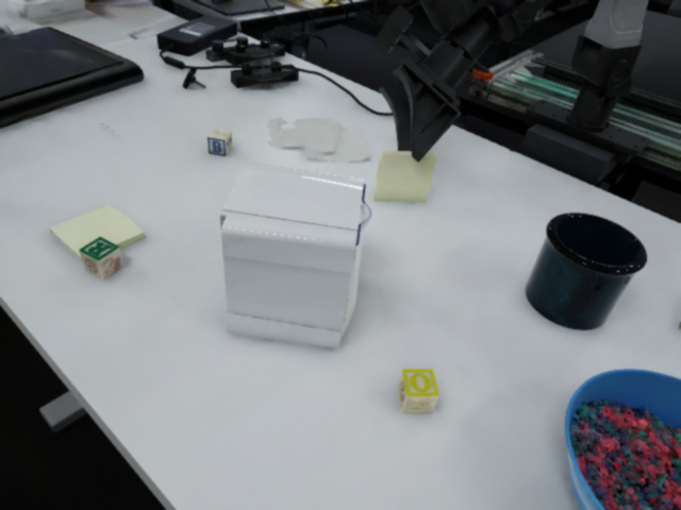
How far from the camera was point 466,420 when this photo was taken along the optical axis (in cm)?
47.5

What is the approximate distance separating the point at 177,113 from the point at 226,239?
539 mm

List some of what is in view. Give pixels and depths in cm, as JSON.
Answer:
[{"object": "white box", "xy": [315, 269], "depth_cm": 45.9}, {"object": "black laptop", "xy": [73, 64], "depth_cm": 93.5}, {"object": "yellow sticky notes", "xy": [412, 177], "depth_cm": 71.9}, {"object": "dark teal mug", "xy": [576, 284], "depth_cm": 54.0}]

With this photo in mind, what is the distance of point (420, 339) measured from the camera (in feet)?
1.792

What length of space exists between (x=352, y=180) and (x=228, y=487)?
0.978ft

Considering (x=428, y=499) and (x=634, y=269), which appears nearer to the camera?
(x=428, y=499)

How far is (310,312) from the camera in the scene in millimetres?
495

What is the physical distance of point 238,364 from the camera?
0.499m

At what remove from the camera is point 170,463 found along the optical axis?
41.8 cm

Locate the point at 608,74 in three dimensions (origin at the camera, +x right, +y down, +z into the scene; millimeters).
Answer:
(408, -275, 785)

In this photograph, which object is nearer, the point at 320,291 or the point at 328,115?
the point at 320,291

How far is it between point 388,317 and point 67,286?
1.151 feet

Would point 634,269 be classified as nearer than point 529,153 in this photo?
Yes

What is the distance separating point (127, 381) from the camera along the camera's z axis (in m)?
0.473

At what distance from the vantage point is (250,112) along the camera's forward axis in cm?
92.5

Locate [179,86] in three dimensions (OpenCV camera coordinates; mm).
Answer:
(-307, -321, 980)

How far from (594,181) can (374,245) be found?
1.425ft

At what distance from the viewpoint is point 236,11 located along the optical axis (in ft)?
4.461
